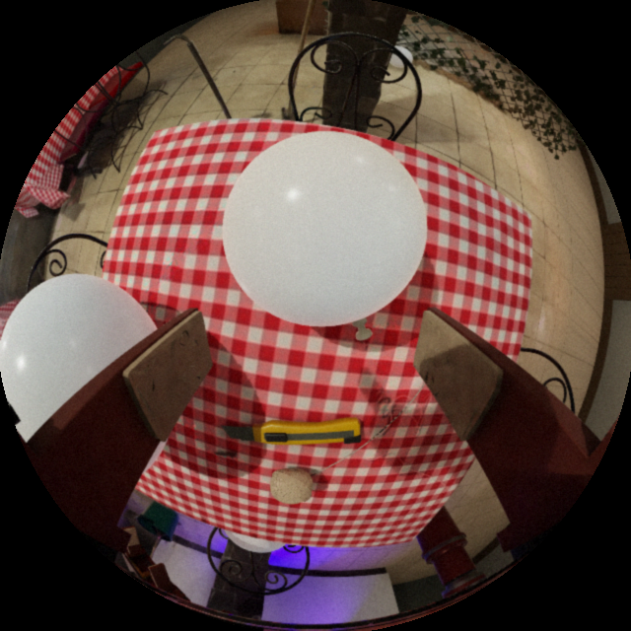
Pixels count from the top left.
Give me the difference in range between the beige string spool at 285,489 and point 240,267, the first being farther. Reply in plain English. The beige string spool at 285,489 is farther by 8.5 cm.
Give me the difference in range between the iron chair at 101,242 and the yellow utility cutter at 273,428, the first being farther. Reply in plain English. The iron chair at 101,242 is farther by 11.5 cm.
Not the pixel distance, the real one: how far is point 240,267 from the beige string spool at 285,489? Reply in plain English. It comes to 24.5 cm.
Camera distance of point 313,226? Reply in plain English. Looks like 8.8 cm.
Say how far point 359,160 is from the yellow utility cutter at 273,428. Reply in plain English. I'd say 26.0 cm.
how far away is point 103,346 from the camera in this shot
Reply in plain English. Roughly 9.8 cm.
